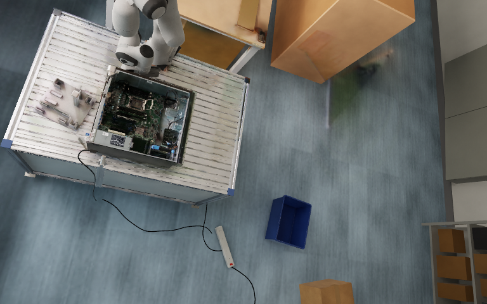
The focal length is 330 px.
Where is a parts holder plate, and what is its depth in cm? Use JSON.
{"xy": [66, 99], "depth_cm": 169.2}
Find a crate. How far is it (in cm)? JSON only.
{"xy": [295, 230], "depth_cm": 298.8}
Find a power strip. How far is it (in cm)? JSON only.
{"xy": [227, 255], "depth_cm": 268.5}
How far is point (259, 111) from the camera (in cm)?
318.5
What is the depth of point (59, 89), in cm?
168.8
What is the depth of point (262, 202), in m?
2.97
